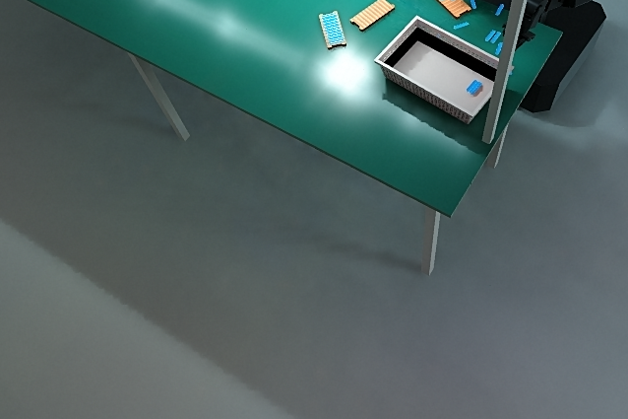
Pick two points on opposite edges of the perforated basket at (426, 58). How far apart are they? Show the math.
Real size ≈ 25.7 cm
Opposite edges: (421, 97), (456, 36)
Size in pixels = √((456 - 421)² + (97 - 36)²) = 70 px
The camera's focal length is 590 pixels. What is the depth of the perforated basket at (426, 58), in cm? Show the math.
Distance = focal length · real size / size in pixels = 590 · 25.7 / 70 = 216.6 cm
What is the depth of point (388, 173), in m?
2.002
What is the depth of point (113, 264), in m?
2.693
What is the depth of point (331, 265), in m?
2.633
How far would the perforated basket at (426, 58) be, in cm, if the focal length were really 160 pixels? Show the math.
Distance = focal length · real size / size in pixels = 160 · 25.7 / 70 = 58.7 cm
